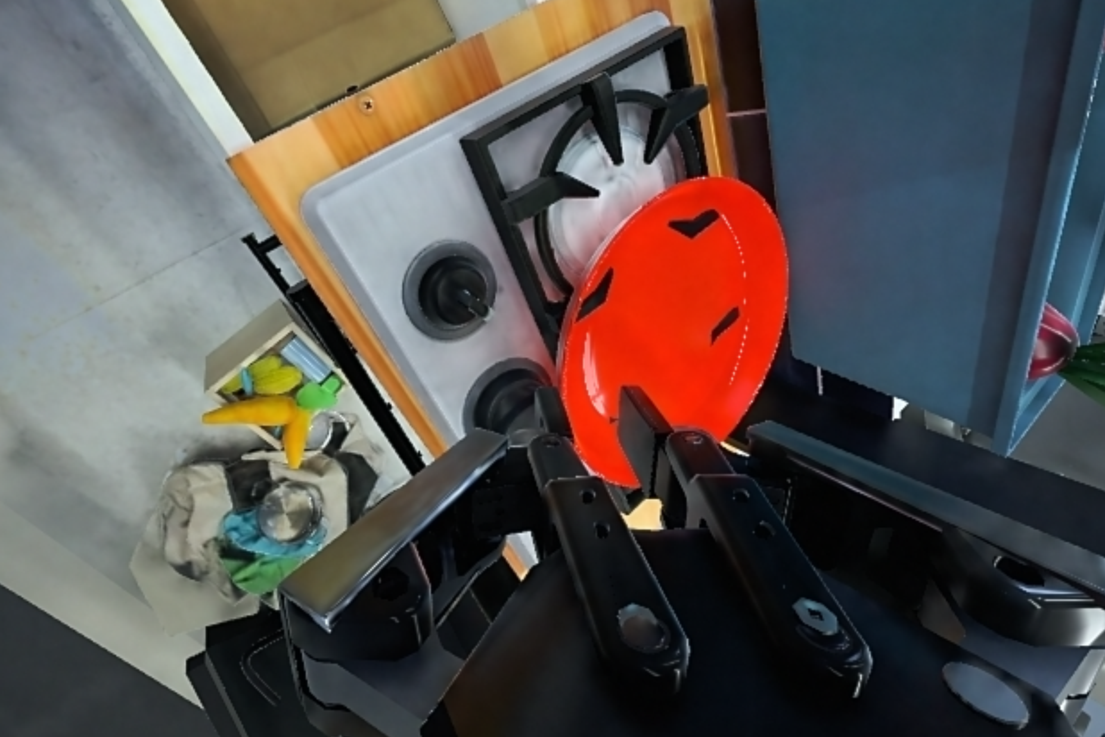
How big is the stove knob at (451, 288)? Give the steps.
Real span ≈ 3.2 cm
Edge pixels: (443, 257), (461, 325)
Span in pixels = sqrt((461 - 443)^2 + (325 - 257)^2) = 70 px
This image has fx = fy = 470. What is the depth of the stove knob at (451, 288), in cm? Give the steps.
Distance = focal length * real span / span in pixels = 470 * 3.2 / 70 = 21.5 cm
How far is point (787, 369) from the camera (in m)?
0.394
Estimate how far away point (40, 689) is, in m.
0.711
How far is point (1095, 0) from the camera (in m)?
0.144
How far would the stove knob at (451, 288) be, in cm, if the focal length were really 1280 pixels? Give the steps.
Distance = focal length * real span / span in pixels = 1280 * 3.2 / 70 = 58.5 cm
